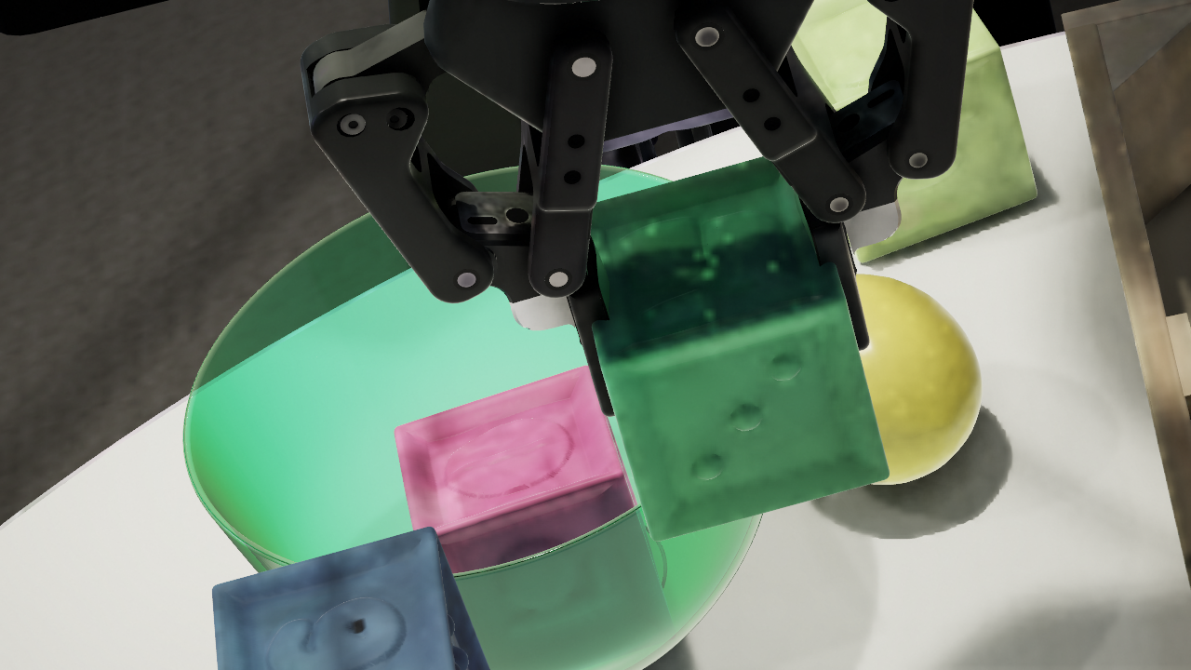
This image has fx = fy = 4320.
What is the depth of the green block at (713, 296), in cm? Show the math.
Physical size: about 7.5 cm
Endpoints: (681, 179), (772, 510)
Size in the image = sqrt((772 - 681)^2 + (510 - 179)^2) = 343 px
Depth = focal length * physical size / size in the image = 4320 * 7.5 / 343 = 94.5 cm
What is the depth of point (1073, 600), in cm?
108.0
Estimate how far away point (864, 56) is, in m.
1.181
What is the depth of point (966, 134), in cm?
118.4
